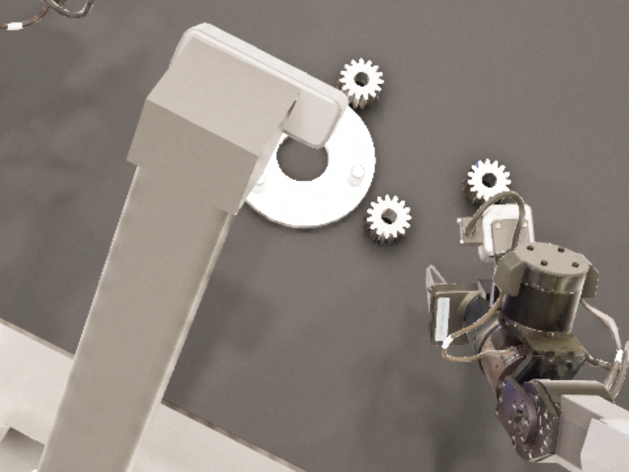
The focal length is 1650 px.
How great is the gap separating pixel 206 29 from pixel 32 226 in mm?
467

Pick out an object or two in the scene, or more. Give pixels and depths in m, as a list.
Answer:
- silver gear (392,231): 1.517 m

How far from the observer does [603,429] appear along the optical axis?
1.097 meters

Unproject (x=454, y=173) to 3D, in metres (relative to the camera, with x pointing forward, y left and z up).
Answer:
(1.569, -0.133, 0.059)

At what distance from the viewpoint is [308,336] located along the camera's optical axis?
150.6cm

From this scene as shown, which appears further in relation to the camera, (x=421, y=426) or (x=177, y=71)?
(x=421, y=426)

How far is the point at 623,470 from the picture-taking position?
1062 mm

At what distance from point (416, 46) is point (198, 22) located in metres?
0.212

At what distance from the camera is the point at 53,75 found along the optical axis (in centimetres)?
155.5

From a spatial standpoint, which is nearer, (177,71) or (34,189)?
(177,71)

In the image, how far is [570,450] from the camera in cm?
115.3

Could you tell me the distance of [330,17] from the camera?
1.604 metres

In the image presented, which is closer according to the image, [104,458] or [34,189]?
[104,458]

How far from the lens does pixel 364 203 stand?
1.550 m

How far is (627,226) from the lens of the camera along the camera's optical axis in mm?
1572

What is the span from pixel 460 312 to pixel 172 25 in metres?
0.433

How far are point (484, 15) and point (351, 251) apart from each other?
281mm

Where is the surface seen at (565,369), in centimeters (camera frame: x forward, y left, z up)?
(123.2, -18.8, -10.0)
